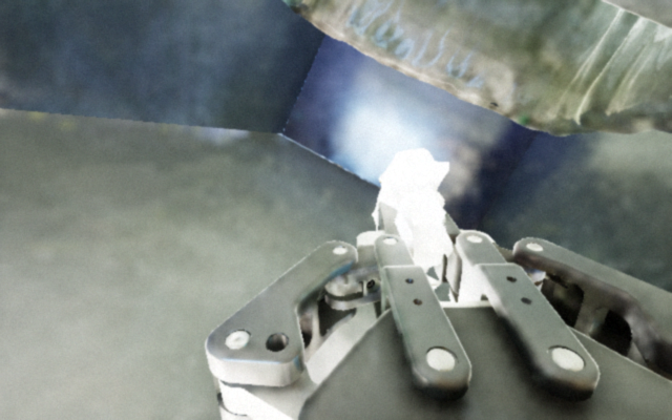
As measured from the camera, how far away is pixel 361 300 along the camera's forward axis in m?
0.124

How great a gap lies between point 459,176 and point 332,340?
526mm

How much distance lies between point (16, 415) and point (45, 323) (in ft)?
0.110

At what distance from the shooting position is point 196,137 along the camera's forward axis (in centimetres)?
41.0

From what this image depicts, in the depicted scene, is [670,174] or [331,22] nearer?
[670,174]

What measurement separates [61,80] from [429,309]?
1.034 feet

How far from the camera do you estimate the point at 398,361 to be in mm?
79

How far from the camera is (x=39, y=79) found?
0.249 m

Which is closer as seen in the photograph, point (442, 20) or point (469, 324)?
point (469, 324)

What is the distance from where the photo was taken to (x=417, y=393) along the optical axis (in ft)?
0.235

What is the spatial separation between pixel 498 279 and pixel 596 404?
0.110 feet

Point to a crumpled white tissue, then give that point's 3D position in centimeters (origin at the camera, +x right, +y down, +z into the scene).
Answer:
[412,197], at (3.2, -0.5, 14.6)

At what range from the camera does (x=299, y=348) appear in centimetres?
8.1

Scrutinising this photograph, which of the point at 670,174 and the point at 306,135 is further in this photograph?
the point at 306,135

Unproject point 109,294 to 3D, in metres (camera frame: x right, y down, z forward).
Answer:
(-0.091, 0.034, 0.141)

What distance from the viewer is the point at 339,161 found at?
686 millimetres

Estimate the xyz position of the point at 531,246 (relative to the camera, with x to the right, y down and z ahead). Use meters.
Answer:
(0.067, 0.012, 0.119)

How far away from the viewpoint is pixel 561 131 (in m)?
0.363
